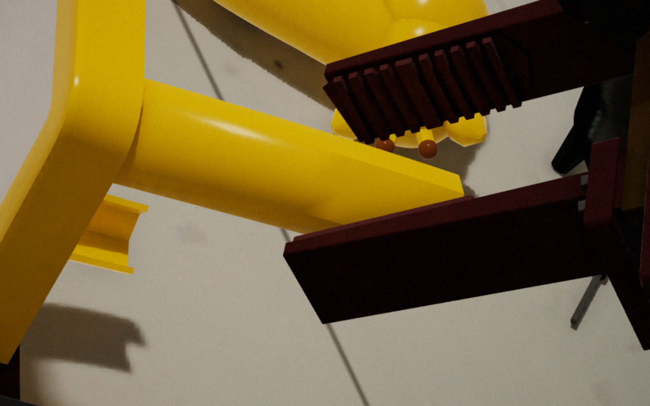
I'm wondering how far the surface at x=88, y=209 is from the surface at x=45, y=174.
1.5 cm
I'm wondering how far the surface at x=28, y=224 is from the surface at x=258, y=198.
5.6 cm
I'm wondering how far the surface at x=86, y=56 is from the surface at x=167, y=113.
2.2 cm
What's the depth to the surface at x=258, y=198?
58.4 cm
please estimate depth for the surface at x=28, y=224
60.1 cm
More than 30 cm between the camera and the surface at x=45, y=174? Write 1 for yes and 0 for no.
1
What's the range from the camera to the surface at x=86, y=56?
58.8 cm
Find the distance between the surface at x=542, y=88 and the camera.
61.1 cm
